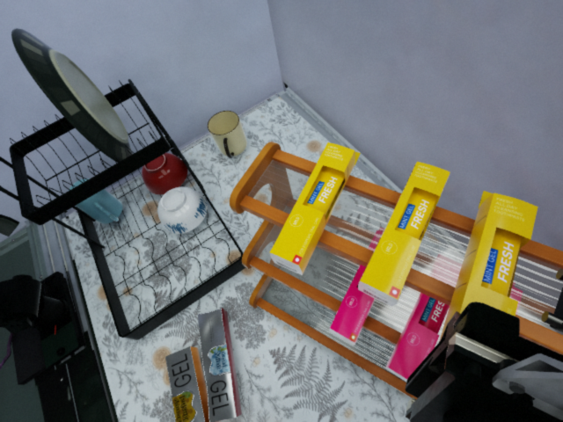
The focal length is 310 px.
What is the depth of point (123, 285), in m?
0.695
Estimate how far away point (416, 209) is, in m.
0.327
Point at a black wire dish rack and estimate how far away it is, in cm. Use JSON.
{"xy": [36, 141], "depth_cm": 61.7}
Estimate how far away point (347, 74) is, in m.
0.640
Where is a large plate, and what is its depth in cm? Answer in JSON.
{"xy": [113, 136], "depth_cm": 51.9}
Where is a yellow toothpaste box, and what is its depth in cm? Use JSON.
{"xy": [502, 213], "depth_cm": 26.5}
